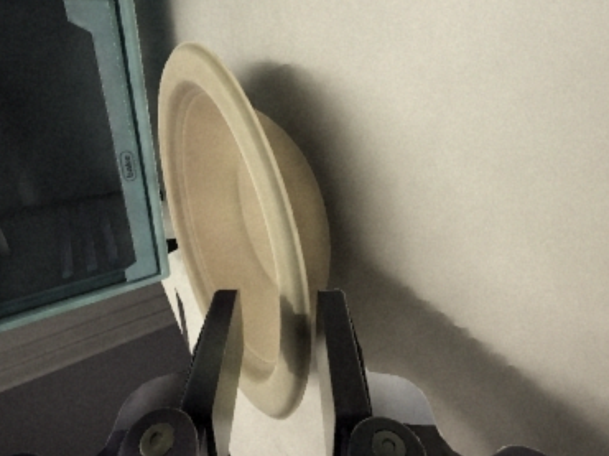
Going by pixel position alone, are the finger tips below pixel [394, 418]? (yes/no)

No.

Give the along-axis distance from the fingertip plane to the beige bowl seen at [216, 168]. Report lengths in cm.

11.5

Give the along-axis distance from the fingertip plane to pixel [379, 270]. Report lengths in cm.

1.7

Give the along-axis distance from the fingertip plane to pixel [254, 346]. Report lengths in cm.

4.7

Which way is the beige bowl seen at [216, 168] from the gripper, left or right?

left

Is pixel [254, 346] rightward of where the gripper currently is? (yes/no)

No.

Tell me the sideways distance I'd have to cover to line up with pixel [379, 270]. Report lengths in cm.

right by 3.3

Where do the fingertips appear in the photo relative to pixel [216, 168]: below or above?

Below.

